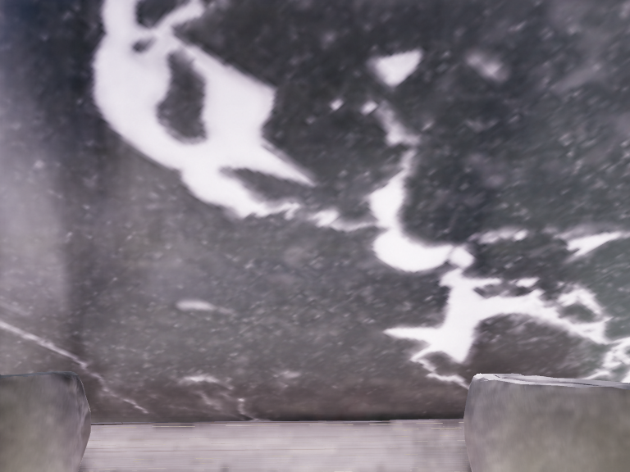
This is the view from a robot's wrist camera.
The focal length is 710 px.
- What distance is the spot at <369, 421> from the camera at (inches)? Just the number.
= 4.9
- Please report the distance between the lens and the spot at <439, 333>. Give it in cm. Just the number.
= 10.8
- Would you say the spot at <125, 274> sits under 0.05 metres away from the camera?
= no
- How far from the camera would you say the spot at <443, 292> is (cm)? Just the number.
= 10.1
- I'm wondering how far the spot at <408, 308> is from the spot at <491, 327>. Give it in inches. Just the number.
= 0.5
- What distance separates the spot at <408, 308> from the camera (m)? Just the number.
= 0.103
